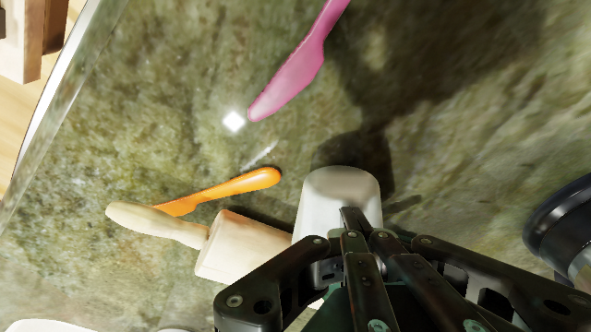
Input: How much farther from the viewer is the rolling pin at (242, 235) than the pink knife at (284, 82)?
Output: 1.7 inches
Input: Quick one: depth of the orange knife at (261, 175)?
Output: 8.5 inches
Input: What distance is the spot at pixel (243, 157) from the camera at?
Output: 8.4 inches
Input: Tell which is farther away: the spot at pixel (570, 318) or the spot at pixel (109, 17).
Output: The spot at pixel (109, 17)
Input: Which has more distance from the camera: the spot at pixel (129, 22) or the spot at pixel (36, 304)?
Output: The spot at pixel (36, 304)
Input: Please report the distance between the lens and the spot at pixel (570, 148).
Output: 8.1 inches
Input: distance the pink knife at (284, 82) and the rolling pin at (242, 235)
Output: 5.3 inches
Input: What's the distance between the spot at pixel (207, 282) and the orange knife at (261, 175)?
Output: 8.6 inches
